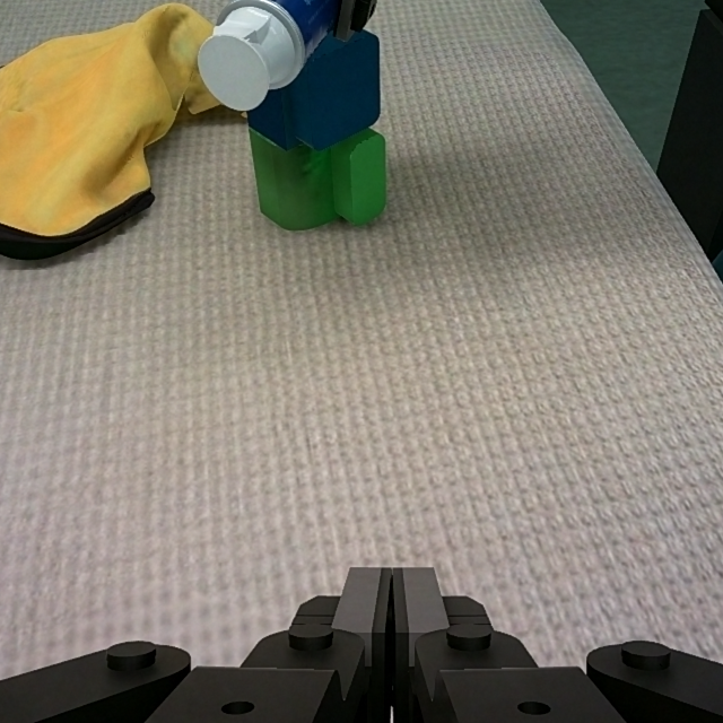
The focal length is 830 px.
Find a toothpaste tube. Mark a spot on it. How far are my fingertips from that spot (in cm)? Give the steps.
Where the fingertips would meet: pixel (391, 643), depth: about 12.9 cm
Toothpaste tube: pixel (246, 46), depth: about 31.7 cm
Forward = object depth - fingertip depth = 31.7 - 12.9 = 18.8 cm
Right of the fingertips: about -5.6 cm
Down from the fingertips: about -16.3 cm
Straight-line distance = sqrt(forward^2 + right^2 + down^2) = sqrt(18.8^2 + (-5.6)^2 + (-16.3)^2) = 25.5 cm
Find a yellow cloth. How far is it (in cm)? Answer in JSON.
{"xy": [23, 184], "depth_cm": 57.0}
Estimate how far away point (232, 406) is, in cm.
44.4
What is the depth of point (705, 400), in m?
0.440
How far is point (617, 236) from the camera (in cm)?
53.3
